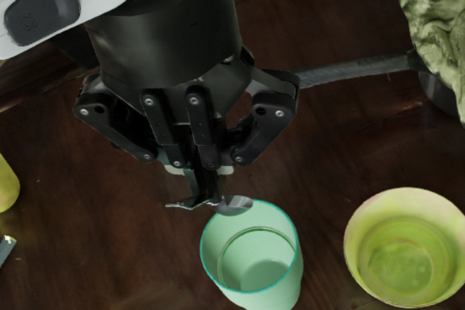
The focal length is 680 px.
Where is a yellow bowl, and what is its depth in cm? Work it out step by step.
Position in the image: (401, 223)
Edges: (404, 187), (404, 307)
Size in the image = 307 - 187 = 120 px
Real size ~ 11.8 cm
Distance = focal length * real size / size in the image = 680 * 11.8 / 120 = 66.9 cm
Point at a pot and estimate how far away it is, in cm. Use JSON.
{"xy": [370, 66], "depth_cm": 69.0}
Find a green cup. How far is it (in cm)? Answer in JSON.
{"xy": [271, 278], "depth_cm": 70.3}
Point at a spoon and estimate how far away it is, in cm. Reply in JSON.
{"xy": [228, 206], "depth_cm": 48.6}
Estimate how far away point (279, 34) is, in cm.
82.0
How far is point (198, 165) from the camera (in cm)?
42.8
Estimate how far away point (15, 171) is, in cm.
83.2
